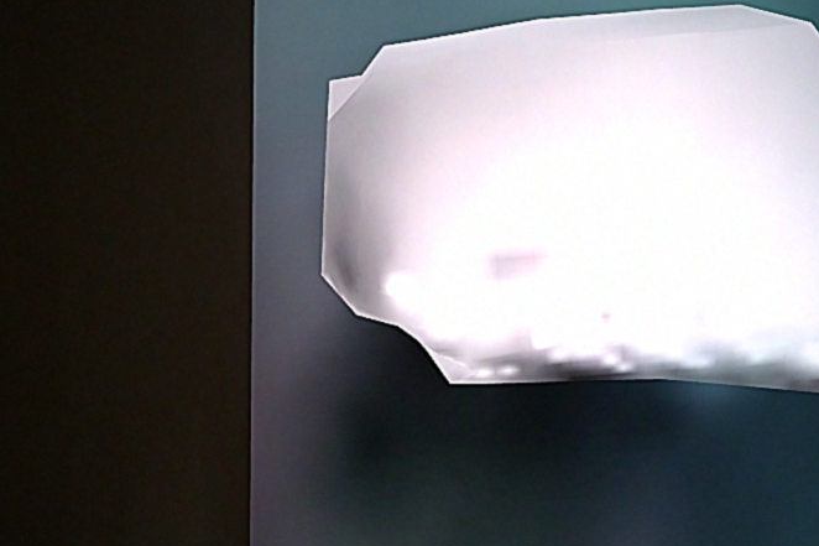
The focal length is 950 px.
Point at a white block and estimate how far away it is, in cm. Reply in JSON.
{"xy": [553, 172], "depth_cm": 25.4}
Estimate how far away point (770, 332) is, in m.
0.261
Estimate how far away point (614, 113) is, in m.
0.254
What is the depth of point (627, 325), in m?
0.261
